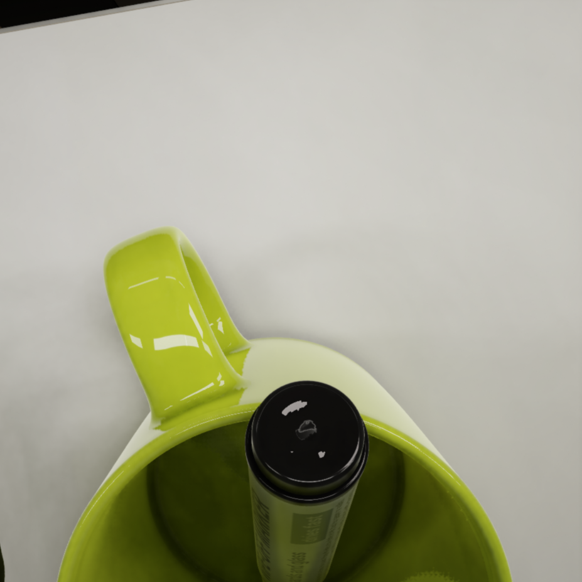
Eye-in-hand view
[request] Give me the side offset to point [569, 464], measured from the fingertips. Report lengths in cm. Answer in JSON. Count right as positive.
[reply] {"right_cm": 8.8}
[request] What lateral and vertical jog brings the TCP onto the line toward point [528, 216]? Report lengths in cm. Answer in JSON. Positive means right and up.
[reply] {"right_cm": 7.3, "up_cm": 0.2}
[request] How far must I push the gripper forward so the fingertips line up with point [528, 216]? Report lengths in cm. Answer in JSON.
[reply] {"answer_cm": 11.7}
[request] If we only count the gripper's forward direction, how far is point [569, 464] from the fingertips? Report lengths in cm. Answer in JSON.
[reply] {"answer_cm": 9.2}
